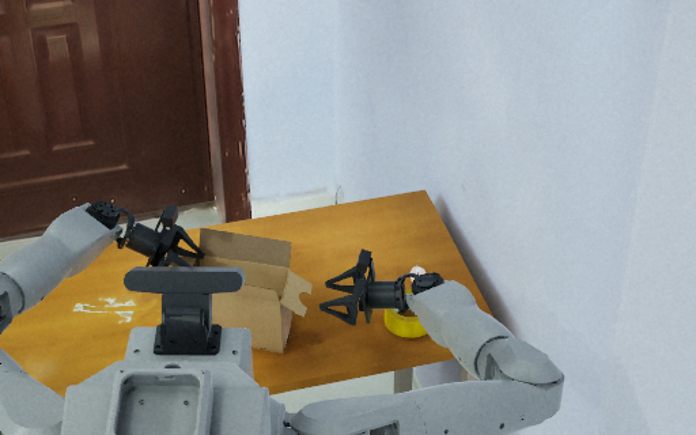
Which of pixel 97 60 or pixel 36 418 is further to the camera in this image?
pixel 97 60

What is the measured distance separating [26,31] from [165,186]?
732mm

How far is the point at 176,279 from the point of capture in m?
1.890

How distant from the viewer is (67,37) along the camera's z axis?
3842 mm

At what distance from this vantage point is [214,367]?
179.2 cm

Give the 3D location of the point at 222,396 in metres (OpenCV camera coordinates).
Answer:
(-0.170, 0.241, 1.735)

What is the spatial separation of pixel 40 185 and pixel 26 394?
2.246 meters

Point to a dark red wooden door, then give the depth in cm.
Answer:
(229, 165), 406.1 cm

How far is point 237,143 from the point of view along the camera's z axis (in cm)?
402.1

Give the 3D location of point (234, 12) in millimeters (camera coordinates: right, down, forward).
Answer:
(-331, -597, 3749)

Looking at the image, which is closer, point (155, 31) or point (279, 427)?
point (279, 427)

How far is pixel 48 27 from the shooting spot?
12.478 ft

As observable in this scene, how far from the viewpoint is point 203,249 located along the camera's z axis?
2.692 m

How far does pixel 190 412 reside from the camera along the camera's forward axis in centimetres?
170.9

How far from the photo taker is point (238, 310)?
2615 millimetres

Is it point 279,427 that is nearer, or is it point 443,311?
point 279,427

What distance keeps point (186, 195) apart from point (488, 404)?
242.5cm

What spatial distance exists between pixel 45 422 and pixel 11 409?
66 millimetres
